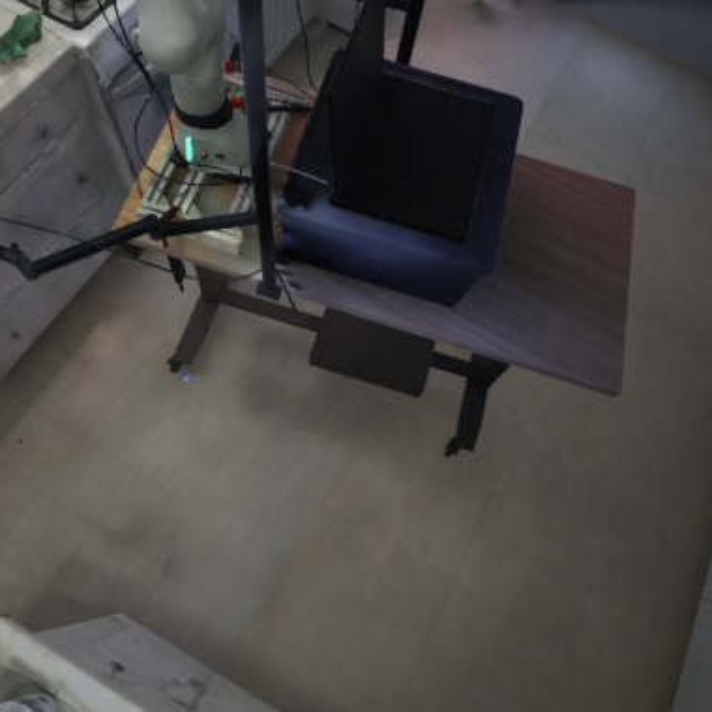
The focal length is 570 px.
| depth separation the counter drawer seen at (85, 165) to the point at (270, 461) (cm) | 29 |
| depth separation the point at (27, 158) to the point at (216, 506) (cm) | 44 |
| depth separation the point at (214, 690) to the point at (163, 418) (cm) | 59 |
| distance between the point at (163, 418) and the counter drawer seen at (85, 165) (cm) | 88 |
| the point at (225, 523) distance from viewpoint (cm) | 194 |
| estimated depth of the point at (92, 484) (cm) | 192 |
